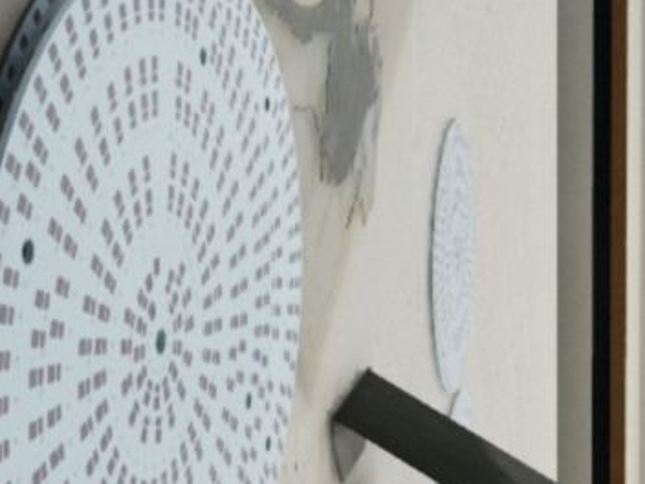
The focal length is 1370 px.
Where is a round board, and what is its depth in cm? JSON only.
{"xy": [448, 266], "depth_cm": 62.3}
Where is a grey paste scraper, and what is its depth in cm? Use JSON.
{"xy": [352, 420], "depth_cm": 42.1}
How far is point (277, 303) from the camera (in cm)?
30.4
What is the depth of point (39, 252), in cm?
18.5
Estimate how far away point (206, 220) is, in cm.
25.0
